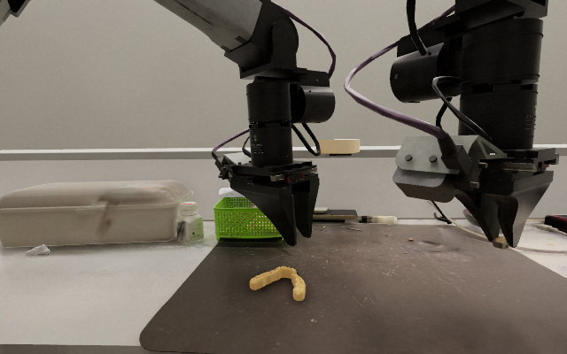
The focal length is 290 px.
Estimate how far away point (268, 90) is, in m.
0.357
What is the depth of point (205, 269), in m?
0.417
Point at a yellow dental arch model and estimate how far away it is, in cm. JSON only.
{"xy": [298, 292], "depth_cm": 33.3}
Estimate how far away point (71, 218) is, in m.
0.512
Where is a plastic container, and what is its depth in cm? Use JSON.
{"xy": [66, 213], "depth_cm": 51.0}
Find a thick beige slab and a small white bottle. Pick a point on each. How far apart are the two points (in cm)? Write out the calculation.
Thick beige slab: at (338, 148), depth ≈ 50.9 cm
Small white bottle: at (186, 226), depth ≈ 51.8 cm
Gap in the image plane ≈ 30.1 cm
Depth gap = 51.8 − 50.9 = 0.9 cm
Straight-line distance = √(gap in the image plane² + depth gap²) = √(30.1² + 0.9²) = 30.1 cm
